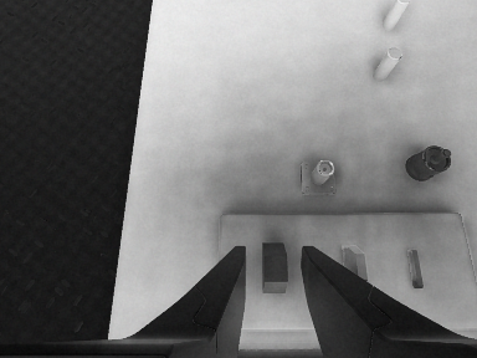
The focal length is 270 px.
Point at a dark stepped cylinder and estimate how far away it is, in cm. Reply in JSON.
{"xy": [426, 165], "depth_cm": 12.8}
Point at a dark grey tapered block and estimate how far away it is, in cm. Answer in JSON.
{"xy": [275, 269], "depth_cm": 10.6}
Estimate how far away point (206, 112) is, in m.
0.154
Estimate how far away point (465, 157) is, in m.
0.145
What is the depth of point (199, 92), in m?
0.158
